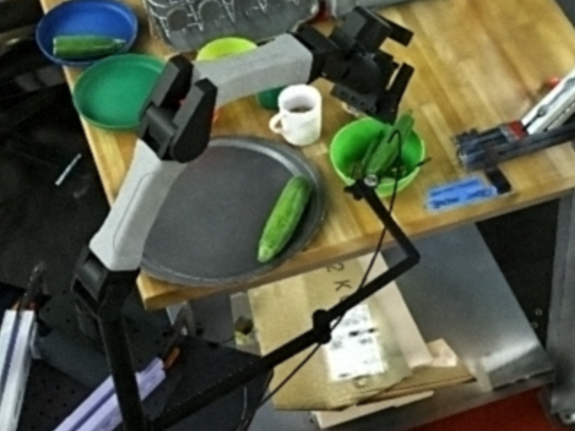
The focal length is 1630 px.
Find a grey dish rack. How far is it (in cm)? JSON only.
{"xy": [178, 18], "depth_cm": 290.7}
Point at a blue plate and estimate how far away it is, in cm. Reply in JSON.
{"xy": [76, 10], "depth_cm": 308.8}
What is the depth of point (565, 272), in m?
3.008
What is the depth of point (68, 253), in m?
3.653
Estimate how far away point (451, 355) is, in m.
3.128
